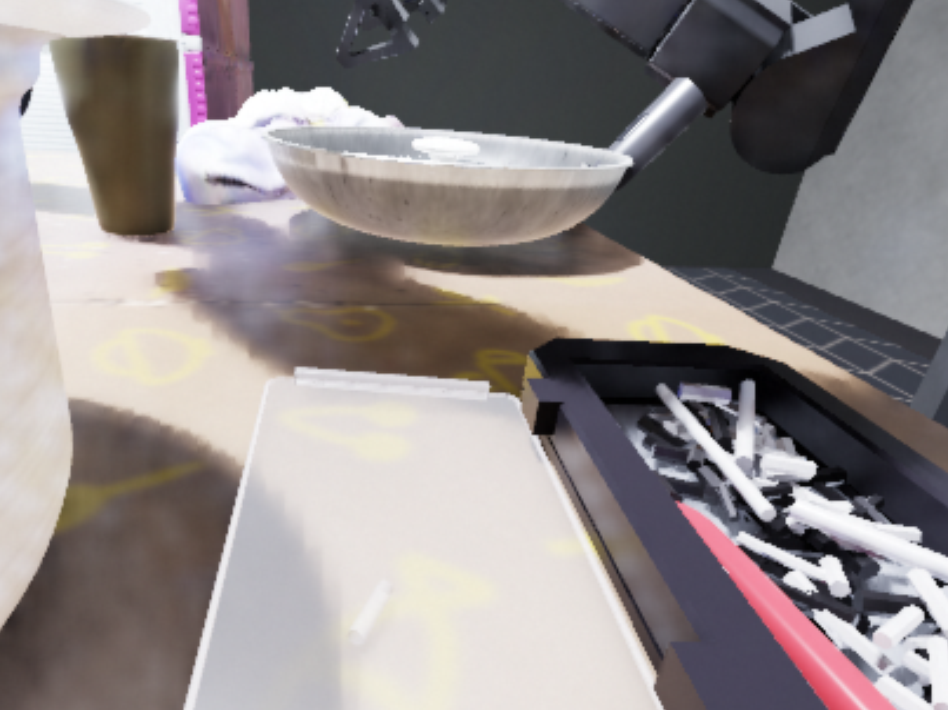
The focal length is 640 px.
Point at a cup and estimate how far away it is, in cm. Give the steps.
Pixel: (139, 74)
Edge pixels: (75, 139), (178, 131)
Size in pixels = sqrt((178 - 75)^2 + (139 - 131)^2) = 103 px
Real size: about 6.2 cm
Distance from the camera = focal length * real size / size in pixels = 640 * 6.2 / 103 = 38.5 cm
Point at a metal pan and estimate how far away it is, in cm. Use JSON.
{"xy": [530, 175], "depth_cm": 38.7}
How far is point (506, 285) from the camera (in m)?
0.392
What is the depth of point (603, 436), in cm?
18.2
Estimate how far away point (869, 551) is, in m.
0.153
